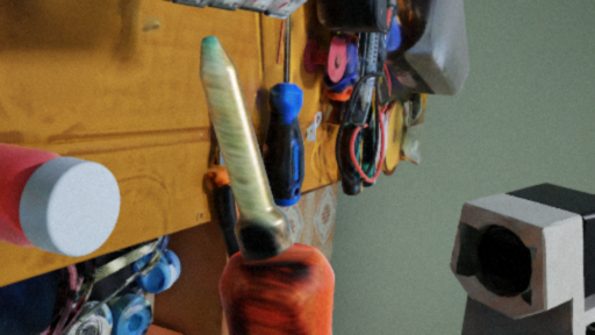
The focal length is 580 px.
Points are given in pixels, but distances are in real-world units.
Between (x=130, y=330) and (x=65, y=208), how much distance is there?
37.1cm

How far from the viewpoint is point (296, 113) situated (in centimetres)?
46.0

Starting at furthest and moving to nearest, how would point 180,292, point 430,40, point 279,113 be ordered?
point 430,40, point 180,292, point 279,113

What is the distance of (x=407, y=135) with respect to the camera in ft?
2.735

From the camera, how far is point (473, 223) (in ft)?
0.592

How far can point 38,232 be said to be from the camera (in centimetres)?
19.2

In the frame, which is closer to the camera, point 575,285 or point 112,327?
point 575,285

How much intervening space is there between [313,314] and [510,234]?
0.080 m

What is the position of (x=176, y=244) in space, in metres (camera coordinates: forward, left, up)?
(0.571, 0.119, -0.076)

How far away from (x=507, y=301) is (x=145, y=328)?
0.436 metres

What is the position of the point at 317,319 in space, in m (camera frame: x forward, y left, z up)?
(0.122, -0.004, -0.032)

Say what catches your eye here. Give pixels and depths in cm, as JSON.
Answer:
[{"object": "blue handled screwdriver", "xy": [289, 177], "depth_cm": 46.9}, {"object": "pink disc", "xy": [338, 62], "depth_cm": 53.2}]

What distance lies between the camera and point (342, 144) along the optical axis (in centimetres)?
62.9

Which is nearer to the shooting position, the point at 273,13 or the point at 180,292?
the point at 273,13

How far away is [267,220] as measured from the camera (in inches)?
4.82

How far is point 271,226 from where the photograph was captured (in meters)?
0.122

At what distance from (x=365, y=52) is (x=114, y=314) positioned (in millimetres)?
351

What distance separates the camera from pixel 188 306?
570mm
